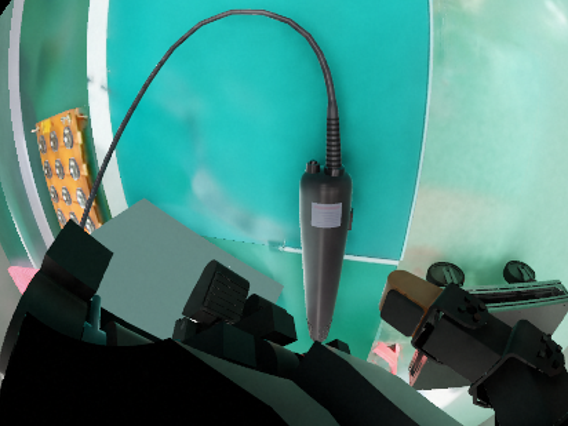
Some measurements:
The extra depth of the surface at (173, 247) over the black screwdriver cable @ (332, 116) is 7.8 centimetres.
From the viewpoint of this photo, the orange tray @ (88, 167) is 24.3 centimetres away.
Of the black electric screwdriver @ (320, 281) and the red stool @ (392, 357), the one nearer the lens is the black electric screwdriver.
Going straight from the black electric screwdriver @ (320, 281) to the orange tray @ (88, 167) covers 29.5 centimetres.
